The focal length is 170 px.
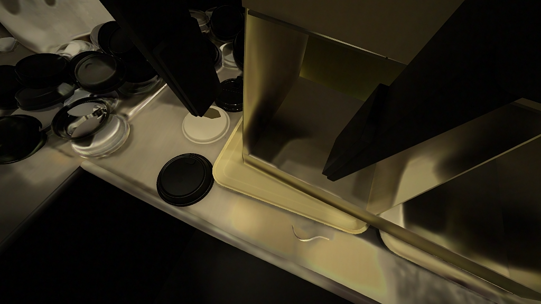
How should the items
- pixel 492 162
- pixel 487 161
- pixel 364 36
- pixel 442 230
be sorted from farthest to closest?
pixel 492 162
pixel 442 230
pixel 487 161
pixel 364 36

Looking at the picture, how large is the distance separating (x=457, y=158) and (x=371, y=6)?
0.498 ft

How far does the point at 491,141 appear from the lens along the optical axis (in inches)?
5.15

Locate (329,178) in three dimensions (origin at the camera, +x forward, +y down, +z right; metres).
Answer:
(0.083, 0.013, 0.028)

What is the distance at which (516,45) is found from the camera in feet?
0.06

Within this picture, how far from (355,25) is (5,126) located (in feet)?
1.70

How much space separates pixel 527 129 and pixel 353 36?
0.13m

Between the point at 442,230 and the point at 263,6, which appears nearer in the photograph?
the point at 263,6

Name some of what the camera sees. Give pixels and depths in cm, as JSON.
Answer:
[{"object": "translucent lid", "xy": [228, 64], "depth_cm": 40.4}, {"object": "black lid", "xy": [193, 174], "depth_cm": 27.3}, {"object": "cream tray", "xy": [222, 169], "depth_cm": 28.3}]

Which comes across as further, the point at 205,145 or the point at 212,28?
the point at 212,28

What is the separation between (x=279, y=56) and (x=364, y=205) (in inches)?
9.78

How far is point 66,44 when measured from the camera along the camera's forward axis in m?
0.38

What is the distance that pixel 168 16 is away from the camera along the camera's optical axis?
0.06 m

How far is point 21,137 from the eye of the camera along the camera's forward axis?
0.28 meters

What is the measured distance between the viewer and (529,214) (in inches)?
9.63

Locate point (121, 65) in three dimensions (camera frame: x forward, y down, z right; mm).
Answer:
(336, -168, -289)

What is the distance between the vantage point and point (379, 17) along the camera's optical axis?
92mm

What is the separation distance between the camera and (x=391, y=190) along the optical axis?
0.732 ft
